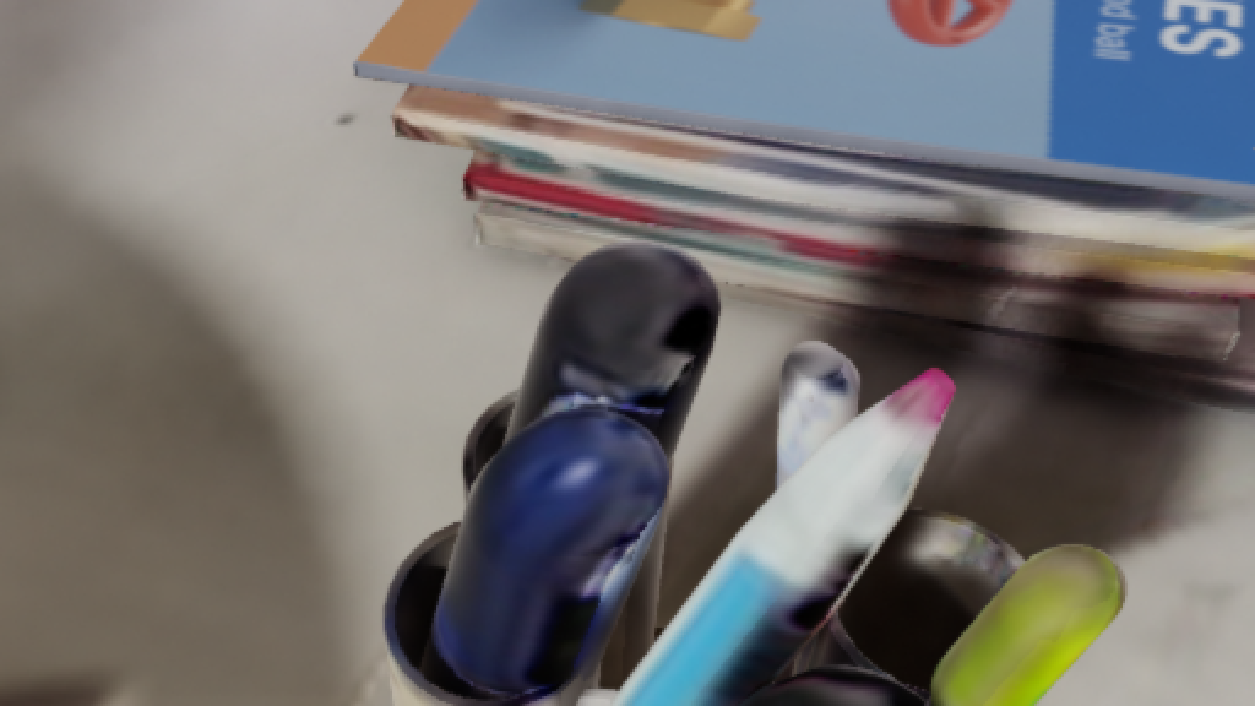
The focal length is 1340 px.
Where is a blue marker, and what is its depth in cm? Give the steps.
Position in the image: (555, 535)
Edges: (458, 531), (634, 582)
Span in pixels = √((634 − 458)² + (582 − 531)²) = 183 px
Real span ≈ 2.0 cm
Distance from the camera = focal length × real span ÷ span in pixels = 1340 × 2.0 ÷ 183 = 14.6 cm
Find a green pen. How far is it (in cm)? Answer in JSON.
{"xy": [1016, 668], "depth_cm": 12.0}
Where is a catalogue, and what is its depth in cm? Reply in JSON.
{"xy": [496, 185], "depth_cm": 34.4}
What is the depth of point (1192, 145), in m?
0.314
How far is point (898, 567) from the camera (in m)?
0.184
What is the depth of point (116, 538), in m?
0.296
